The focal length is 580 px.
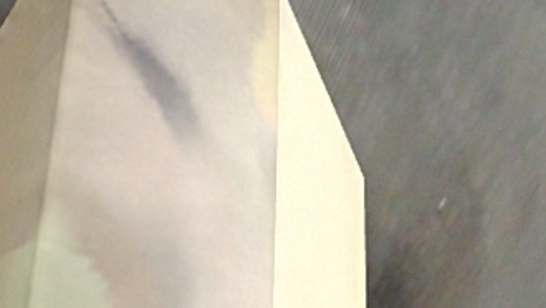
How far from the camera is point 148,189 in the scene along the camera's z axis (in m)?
0.107

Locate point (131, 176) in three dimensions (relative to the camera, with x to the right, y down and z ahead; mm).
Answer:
(-27, 4, 106)

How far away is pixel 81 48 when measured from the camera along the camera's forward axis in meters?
0.107

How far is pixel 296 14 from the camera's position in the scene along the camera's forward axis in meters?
0.359

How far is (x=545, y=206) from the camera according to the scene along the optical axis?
21.03 inches

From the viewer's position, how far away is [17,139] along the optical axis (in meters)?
0.118

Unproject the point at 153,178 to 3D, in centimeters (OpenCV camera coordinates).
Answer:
(-2.3, 0.5, 10.9)

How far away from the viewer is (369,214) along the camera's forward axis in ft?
1.281

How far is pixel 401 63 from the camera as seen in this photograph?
0.420 m

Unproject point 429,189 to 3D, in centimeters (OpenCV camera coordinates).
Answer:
(10.6, 2.7, 43.2)

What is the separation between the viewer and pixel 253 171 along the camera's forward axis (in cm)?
12.7

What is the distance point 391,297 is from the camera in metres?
0.400
